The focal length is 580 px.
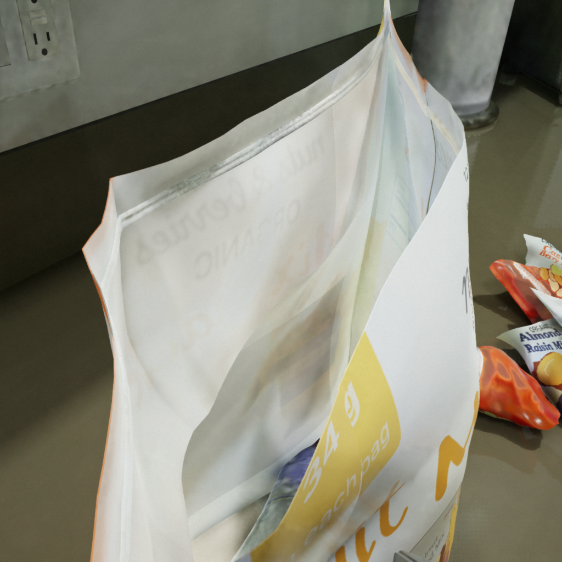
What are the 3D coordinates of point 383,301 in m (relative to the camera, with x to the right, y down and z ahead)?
(0.020, 0.004, 0.112)

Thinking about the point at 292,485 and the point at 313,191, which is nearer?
the point at 313,191

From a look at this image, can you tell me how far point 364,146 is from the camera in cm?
23.9

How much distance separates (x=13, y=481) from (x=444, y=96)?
0.725 metres

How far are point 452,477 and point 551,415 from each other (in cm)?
25.7

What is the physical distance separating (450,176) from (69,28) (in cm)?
45.2

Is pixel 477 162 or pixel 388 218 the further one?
pixel 477 162

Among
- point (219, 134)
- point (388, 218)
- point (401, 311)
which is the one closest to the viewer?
point (401, 311)

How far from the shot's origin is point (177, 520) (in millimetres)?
178

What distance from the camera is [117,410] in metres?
0.091

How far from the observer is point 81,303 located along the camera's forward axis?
0.492 meters

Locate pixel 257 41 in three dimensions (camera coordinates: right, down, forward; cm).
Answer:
(-2.8, -28.4, 69.5)

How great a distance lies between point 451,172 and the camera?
13.8 cm

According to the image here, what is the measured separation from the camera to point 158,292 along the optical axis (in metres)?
0.169

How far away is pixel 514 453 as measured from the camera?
1.271 ft

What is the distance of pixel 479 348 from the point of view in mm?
417

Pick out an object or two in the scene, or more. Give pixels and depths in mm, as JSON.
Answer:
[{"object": "big packet", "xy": [320, 248], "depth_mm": 233}]
